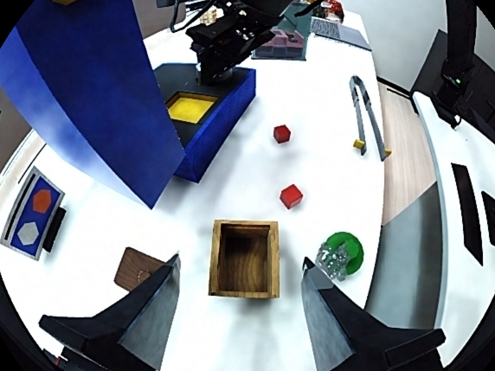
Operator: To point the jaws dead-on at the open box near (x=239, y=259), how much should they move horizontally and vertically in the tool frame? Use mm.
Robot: left by 4 mm, down by 36 mm
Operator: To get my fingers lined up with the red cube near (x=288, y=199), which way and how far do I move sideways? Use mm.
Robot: right by 38 mm
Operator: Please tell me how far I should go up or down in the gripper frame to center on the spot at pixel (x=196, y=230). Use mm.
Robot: down by 25 mm
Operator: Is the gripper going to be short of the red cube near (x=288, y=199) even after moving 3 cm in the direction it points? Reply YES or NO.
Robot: YES
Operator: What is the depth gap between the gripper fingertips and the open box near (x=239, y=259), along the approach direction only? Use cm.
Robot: 4 cm
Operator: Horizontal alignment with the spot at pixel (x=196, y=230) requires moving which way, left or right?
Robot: left
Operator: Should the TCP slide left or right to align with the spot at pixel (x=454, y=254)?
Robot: right
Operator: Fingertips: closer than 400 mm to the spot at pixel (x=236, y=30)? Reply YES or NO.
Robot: YES
